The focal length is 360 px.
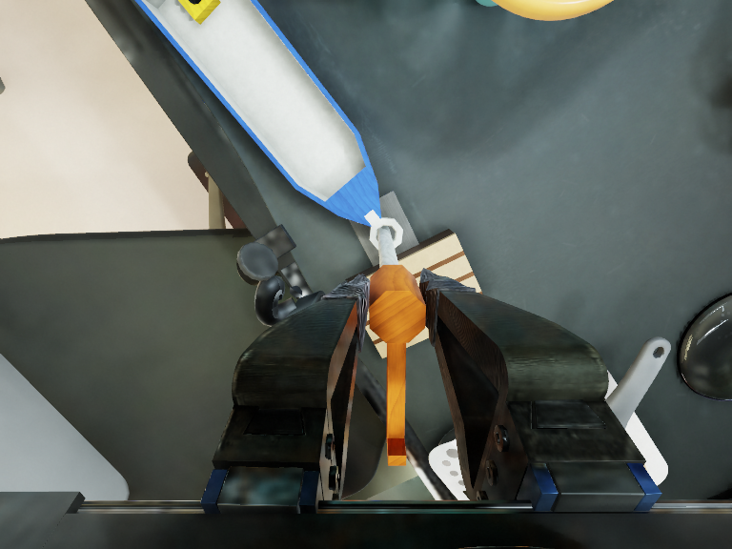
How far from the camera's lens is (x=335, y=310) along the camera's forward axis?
105mm

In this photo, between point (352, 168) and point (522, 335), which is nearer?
point (522, 335)

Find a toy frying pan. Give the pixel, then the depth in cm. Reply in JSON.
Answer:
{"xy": [640, 378], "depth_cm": 26.5}

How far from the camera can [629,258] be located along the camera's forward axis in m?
0.309

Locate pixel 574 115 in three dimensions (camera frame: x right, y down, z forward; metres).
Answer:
(0.161, -0.123, 0.277)

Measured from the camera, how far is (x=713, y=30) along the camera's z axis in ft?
0.851

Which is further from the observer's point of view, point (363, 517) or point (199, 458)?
point (199, 458)

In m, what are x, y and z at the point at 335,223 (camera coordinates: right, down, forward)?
(-0.026, -0.043, 0.305)

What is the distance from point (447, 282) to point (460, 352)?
0.081 feet

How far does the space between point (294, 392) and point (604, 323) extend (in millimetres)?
345

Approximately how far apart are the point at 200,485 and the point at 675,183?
0.827 metres

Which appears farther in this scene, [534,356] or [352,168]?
[352,168]

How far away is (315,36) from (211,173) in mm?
133

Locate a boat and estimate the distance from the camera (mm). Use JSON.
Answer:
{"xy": [225, 34], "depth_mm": 262}

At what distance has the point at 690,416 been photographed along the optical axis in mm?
353

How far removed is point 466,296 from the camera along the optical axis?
0.110 meters

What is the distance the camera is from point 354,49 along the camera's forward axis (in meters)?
0.267

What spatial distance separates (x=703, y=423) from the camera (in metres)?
0.355

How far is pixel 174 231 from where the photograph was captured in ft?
1.851
